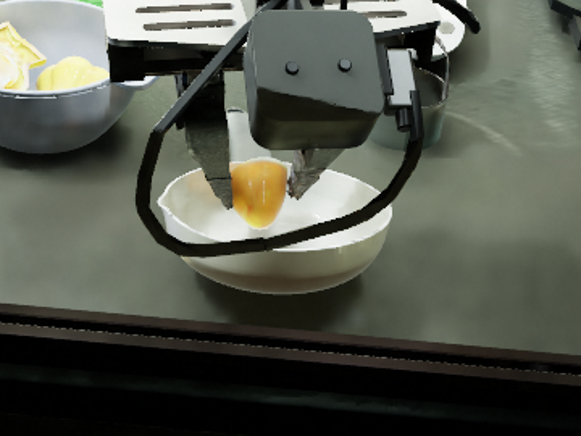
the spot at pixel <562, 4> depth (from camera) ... 73.4 cm
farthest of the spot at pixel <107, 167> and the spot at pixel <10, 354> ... the spot at pixel <107, 167>
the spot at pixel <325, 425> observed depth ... 44.7 cm
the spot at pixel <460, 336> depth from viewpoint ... 48.0 cm
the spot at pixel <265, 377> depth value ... 44.2 cm
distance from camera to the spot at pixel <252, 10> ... 40.2 cm
